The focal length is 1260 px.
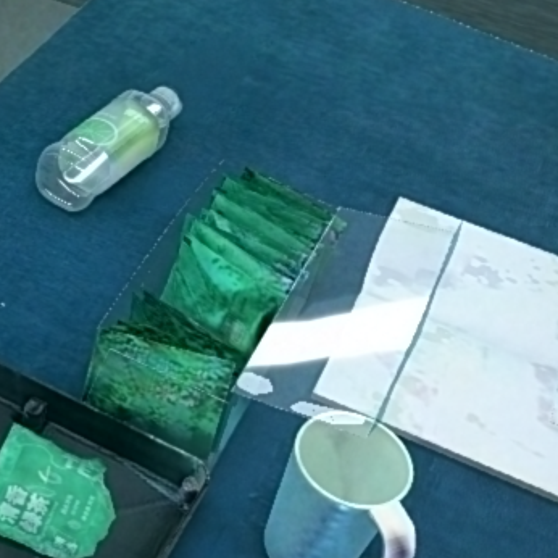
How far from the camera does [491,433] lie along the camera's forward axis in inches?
39.66

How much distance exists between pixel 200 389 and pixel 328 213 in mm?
225

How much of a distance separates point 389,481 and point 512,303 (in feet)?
1.072

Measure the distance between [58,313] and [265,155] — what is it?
0.312 metres

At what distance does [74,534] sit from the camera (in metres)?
0.843

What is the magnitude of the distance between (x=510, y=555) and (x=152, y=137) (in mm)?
474

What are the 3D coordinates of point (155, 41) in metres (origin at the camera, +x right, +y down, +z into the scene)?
(-0.130, -0.252, 1.320)

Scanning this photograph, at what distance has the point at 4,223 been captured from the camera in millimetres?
1056

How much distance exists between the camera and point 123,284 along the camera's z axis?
1038 millimetres

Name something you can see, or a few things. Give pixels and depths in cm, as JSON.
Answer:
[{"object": "green tea sachet", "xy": [47, 513], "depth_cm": 84.3}, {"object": "clear bottle", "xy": [65, 183], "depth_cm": 106.1}, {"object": "light blue cup", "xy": [337, 476], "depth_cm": 88.9}]

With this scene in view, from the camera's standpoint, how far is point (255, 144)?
122.8 cm

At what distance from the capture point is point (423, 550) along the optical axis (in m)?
0.917

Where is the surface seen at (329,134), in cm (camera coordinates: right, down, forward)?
(5.0, -14.5, 127.0)

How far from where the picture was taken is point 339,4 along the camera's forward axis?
1.470 meters

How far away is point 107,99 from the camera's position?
1.223m
